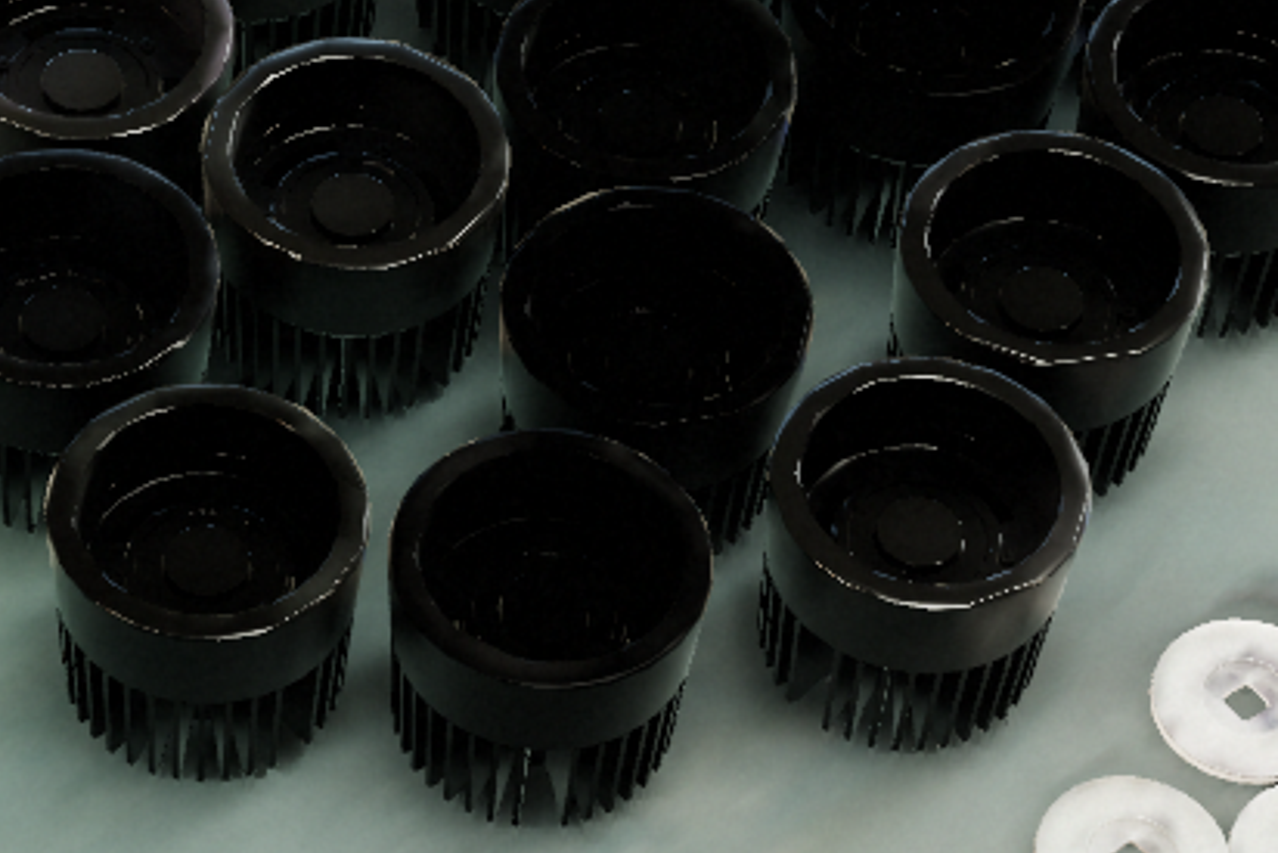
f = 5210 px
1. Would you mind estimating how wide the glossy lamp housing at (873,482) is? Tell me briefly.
About 56 millimeters, judging by the image.
